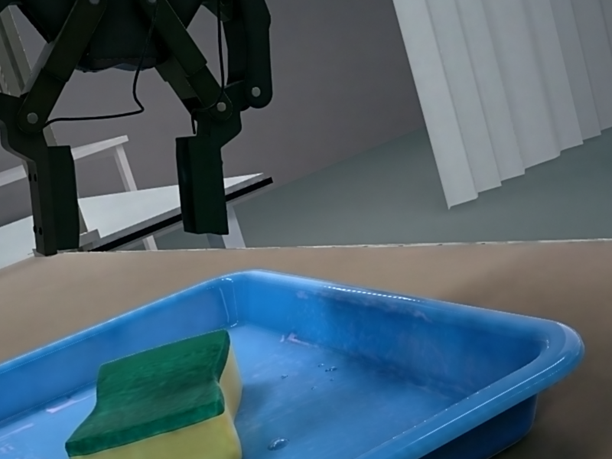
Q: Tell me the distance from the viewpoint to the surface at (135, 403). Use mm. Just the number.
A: 396
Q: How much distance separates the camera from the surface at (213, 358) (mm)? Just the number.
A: 424
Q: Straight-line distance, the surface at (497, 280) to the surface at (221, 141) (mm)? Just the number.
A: 193
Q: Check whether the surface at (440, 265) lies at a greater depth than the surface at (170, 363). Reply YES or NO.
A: YES
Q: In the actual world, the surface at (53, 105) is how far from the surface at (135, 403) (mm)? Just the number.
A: 135
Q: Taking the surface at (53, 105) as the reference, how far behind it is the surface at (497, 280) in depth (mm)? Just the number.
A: 138
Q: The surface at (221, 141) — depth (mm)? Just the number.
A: 422
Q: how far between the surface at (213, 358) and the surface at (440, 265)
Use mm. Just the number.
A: 211
